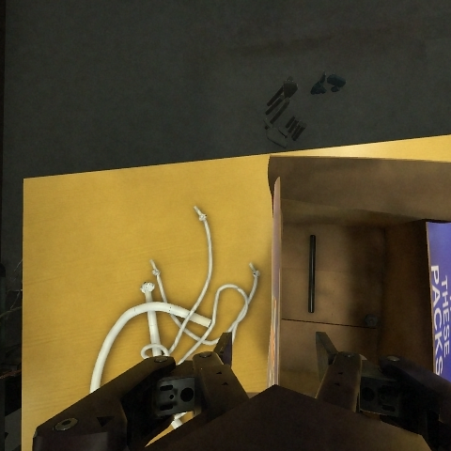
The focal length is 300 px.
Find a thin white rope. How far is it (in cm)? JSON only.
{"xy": [200, 339], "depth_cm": 47.9}
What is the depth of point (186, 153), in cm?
156.6
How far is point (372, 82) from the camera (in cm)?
152.0
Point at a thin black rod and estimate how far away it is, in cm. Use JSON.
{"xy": [312, 263], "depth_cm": 47.7}
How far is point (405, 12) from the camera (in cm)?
154.0
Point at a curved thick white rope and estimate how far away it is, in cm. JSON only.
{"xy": [151, 305], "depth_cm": 47.6}
